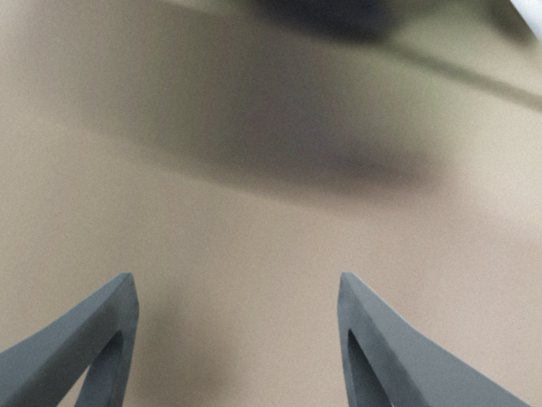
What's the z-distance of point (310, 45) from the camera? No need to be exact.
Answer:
63 cm from the camera.
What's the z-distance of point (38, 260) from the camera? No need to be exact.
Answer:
54 cm from the camera.
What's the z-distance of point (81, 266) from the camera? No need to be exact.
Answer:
54 cm from the camera.
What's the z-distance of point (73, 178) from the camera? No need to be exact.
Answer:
57 cm from the camera.
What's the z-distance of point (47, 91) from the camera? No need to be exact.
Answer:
61 cm from the camera.
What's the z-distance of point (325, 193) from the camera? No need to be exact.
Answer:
57 cm from the camera.
